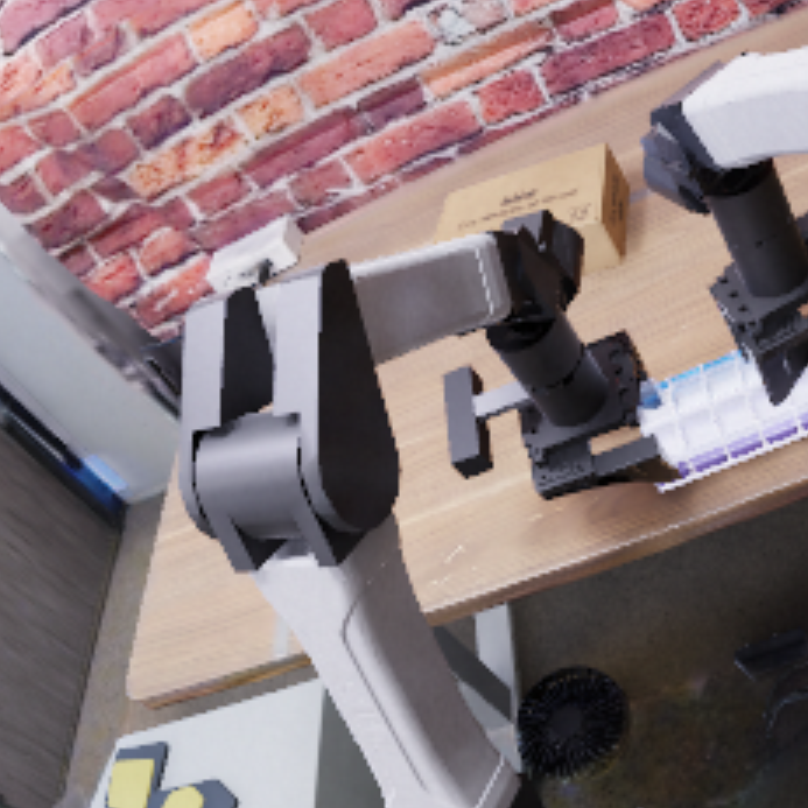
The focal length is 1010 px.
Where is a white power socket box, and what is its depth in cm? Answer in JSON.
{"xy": [229, 274], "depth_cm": 141.2}
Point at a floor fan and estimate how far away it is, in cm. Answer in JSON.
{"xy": [578, 708], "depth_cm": 163.0}
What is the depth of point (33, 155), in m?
1.339
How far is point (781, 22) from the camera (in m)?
1.276
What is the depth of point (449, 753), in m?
0.508
